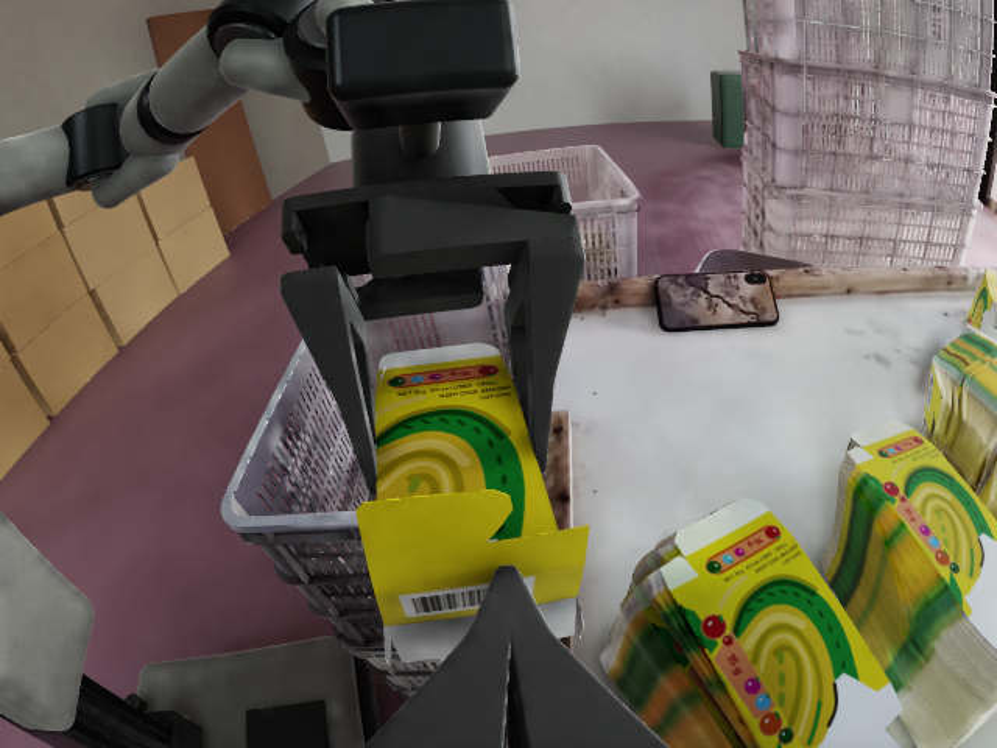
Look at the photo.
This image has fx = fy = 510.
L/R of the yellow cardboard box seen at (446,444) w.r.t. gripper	left
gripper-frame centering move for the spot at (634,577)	6.9 cm right, 10.0 cm down
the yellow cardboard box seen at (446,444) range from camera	18.0 cm
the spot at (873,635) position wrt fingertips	23.4 cm right, 14.8 cm down, 6.2 cm forward
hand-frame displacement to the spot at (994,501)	33.2 cm right, 7.1 cm down, 8.3 cm forward
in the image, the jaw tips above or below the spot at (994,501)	below
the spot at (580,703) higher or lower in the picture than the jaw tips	lower
